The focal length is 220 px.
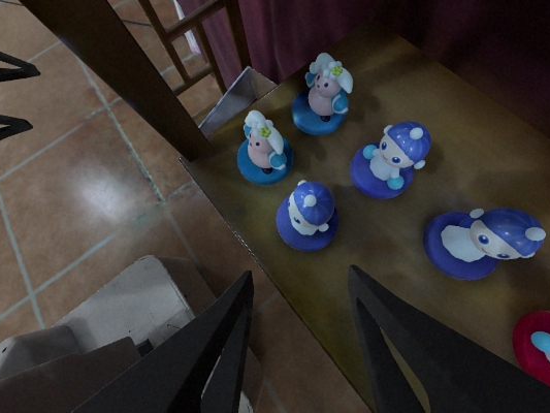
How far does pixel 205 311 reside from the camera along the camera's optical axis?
75 mm

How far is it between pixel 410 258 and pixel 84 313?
0.78 metres

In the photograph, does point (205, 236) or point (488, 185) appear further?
point (205, 236)

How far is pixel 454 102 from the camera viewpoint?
0.17 m

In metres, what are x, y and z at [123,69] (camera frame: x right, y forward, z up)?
(-0.069, 0.102, 0.063)

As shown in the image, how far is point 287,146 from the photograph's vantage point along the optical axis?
0.17 meters

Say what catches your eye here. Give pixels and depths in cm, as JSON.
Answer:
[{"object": "blue hatted figurine", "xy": [299, 227], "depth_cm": 14.6}, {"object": "lamb figurine", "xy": [273, 156], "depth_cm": 14.8}]

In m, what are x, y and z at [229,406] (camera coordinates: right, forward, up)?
(-0.016, 0.080, -0.072)

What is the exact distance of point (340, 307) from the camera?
0.473 feet

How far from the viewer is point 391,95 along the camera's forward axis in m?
0.18

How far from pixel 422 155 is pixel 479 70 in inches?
6.69

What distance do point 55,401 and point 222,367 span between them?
429 millimetres

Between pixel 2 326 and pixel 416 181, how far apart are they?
140.2 cm

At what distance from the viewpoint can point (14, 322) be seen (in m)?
0.85

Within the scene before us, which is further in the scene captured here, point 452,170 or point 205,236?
point 205,236

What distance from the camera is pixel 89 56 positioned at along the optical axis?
91 millimetres

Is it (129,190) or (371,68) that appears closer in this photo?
(371,68)

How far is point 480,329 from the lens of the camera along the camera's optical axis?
5.20 inches
